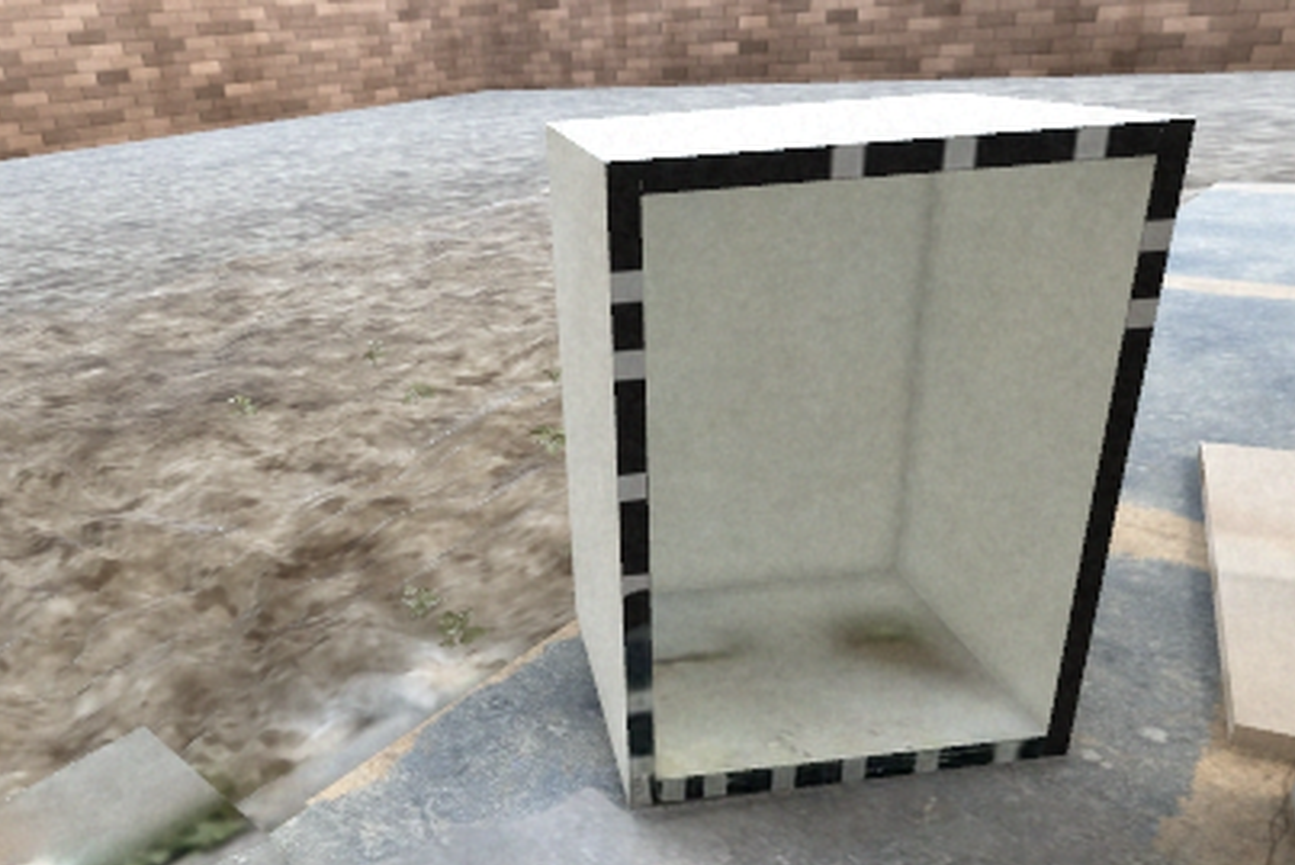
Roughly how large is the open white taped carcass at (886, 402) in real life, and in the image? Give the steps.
Actual size ≈ 47.0 cm
Edge pixels: (868, 99), (910, 774)
Size in pixels = √((910 - 868)² + (774 - 99)²) = 676 px
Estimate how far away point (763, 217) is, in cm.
81.9
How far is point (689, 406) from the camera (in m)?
0.884
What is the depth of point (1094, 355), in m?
0.640
